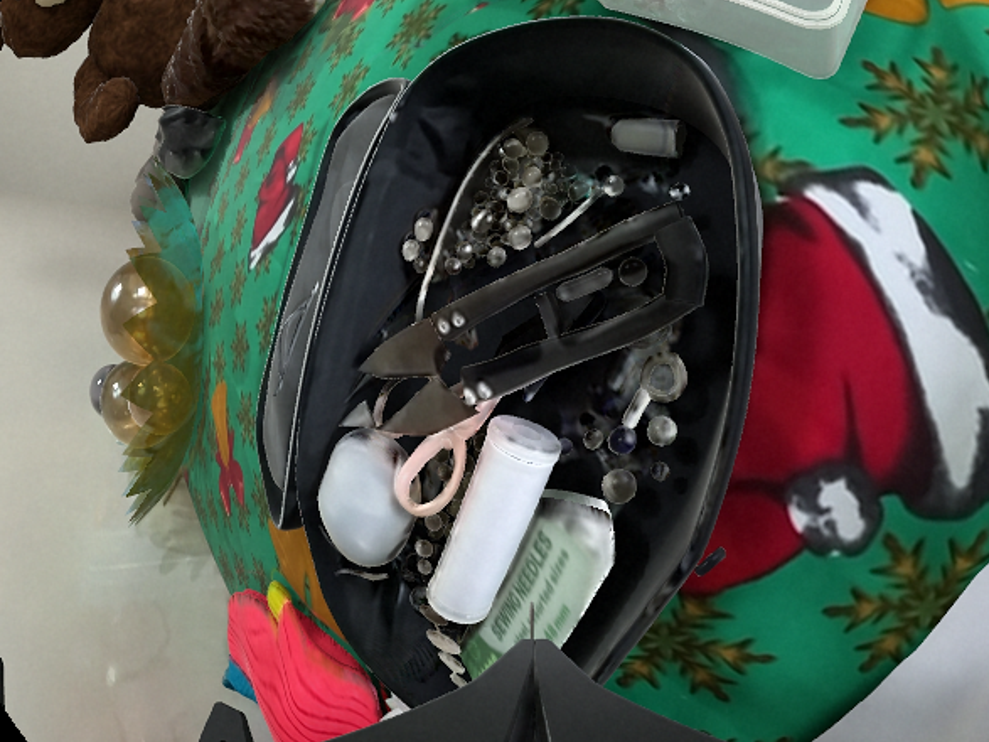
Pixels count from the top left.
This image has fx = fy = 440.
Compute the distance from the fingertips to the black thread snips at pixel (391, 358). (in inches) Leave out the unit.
3.5
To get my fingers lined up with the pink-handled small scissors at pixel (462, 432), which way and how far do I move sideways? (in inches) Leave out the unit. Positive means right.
-0.8
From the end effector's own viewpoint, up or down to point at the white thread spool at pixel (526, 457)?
up
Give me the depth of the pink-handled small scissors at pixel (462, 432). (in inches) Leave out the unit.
4.4
